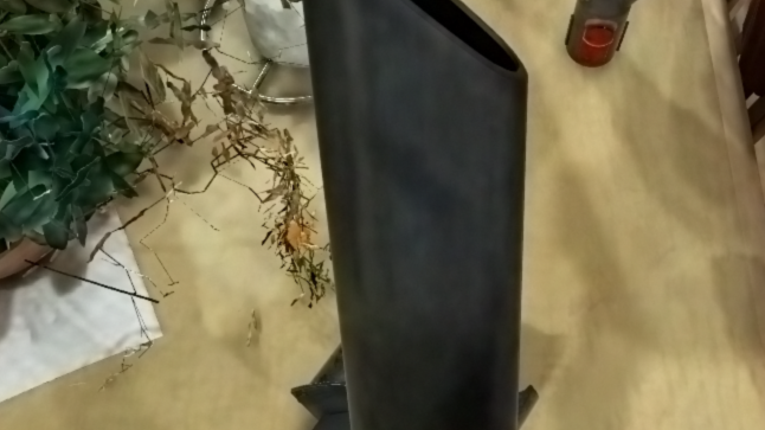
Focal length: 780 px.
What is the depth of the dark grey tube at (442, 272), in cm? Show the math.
True size ≈ 3.3 cm
Edges: (335, 285), (522, 264)
Size in pixels = √((522 - 335)² + (285 - 264)²) = 188 px
Distance from the camera = focal length · true size / size in pixels = 780 · 3.3 / 188 = 13.7 cm
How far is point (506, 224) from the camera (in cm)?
12.4
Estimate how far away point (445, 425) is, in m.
0.143
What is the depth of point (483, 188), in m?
0.119
